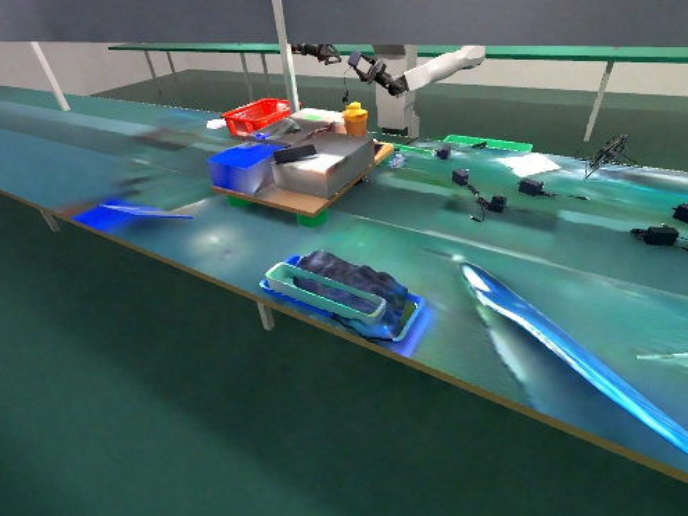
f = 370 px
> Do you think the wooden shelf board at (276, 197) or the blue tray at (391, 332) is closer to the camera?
the blue tray
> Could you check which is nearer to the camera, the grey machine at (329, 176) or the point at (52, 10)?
the grey machine at (329, 176)
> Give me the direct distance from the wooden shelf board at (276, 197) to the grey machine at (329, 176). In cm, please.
20 centimetres
